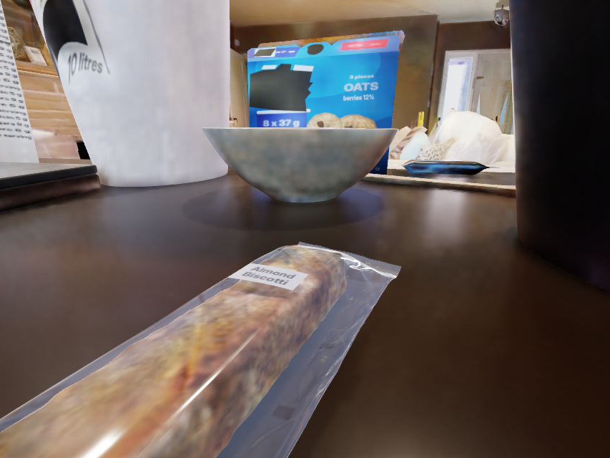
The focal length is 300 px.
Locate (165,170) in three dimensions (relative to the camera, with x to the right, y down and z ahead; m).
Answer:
(-0.147, -0.062, 0.338)

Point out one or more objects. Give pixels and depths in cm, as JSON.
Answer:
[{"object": "blue packet", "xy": [468, 167], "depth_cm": 38.0}, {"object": "black closed laptop", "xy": [58, 179], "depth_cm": 28.8}, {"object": "bowl", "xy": [277, 162], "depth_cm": 21.2}]

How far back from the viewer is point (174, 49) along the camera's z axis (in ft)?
0.988

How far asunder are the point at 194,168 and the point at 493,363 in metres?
0.344

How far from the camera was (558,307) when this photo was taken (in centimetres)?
10.4

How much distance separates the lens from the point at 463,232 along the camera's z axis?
7.14 inches

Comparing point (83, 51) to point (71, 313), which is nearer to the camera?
point (71, 313)

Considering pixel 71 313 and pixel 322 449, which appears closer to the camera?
pixel 322 449

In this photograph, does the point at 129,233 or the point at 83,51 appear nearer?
the point at 129,233

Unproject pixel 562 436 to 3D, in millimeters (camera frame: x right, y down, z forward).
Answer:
(55, 44, 60)

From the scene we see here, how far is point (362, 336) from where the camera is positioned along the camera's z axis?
9.4 cm

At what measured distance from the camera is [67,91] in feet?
1.022

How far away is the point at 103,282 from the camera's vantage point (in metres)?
0.134

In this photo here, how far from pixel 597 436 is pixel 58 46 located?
41.5 cm

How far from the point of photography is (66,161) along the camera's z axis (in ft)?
1.914

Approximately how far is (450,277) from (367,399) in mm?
77

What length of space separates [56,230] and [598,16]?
0.924 ft

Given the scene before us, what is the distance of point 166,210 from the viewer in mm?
245
